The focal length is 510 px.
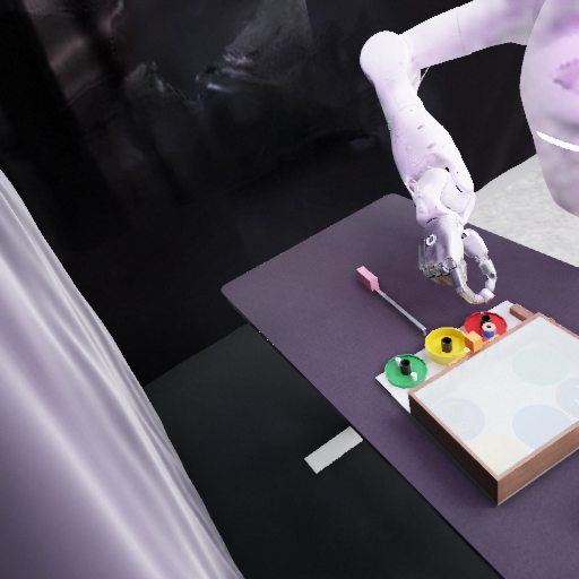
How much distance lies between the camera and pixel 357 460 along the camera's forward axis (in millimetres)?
1618

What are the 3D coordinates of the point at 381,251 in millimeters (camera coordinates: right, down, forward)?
(223, -92, 1228)

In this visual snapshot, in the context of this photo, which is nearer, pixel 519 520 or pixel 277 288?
pixel 519 520

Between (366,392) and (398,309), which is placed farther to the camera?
(398,309)

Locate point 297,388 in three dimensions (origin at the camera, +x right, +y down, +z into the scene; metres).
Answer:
(0.032, 0.372, 1.909)

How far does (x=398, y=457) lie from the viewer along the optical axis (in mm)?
791

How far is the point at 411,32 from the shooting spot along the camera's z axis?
103.3 centimetres

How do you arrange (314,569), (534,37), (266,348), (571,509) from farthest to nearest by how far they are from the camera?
(266,348)
(314,569)
(534,37)
(571,509)

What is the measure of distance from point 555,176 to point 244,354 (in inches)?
56.72

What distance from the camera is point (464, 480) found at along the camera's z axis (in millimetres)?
737

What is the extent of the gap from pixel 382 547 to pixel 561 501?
2.749ft

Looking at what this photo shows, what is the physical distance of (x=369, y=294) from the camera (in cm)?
111.4

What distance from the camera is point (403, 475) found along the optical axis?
765mm

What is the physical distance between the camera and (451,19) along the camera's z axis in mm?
982

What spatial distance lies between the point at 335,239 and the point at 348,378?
18.95 inches

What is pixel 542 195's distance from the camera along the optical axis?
250.9cm

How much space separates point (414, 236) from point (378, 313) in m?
0.284

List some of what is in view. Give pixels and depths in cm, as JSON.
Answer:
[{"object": "pink block", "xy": [369, 277], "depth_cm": 110.9}, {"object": "green dish", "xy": [403, 372], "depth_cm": 89.9}, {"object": "glass-topped box", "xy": [518, 438], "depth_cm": 70.0}]
